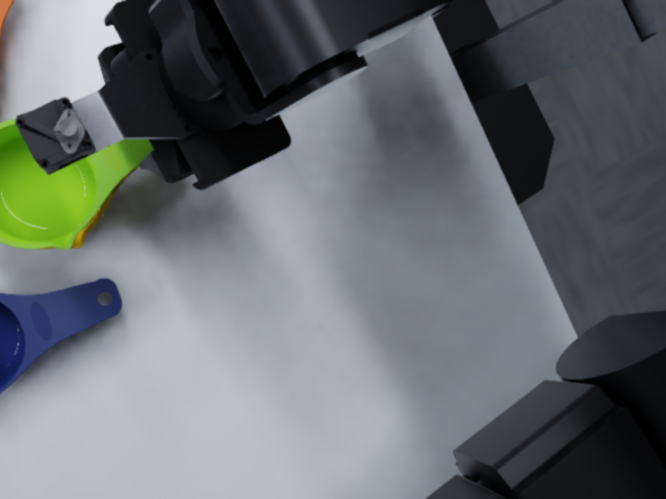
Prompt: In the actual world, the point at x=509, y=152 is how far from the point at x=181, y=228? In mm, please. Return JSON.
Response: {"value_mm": 758}

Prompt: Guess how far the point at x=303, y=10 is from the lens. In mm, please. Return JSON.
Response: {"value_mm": 289}

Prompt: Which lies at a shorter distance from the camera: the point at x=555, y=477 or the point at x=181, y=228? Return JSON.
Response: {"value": "point at x=555, y=477"}

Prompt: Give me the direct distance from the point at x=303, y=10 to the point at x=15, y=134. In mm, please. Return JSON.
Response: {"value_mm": 251}

